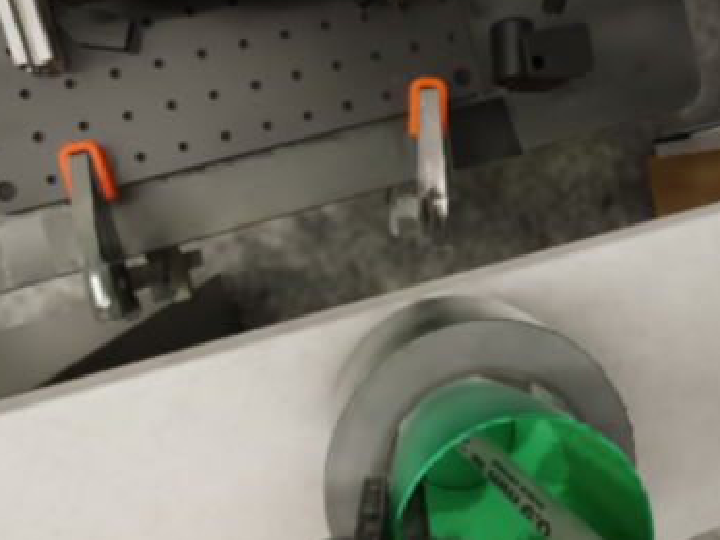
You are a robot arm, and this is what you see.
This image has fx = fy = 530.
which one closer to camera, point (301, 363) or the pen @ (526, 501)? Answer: the pen @ (526, 501)
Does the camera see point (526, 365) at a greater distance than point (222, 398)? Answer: no
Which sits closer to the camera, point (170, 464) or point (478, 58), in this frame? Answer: point (170, 464)
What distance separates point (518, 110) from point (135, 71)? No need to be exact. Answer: 24 cm
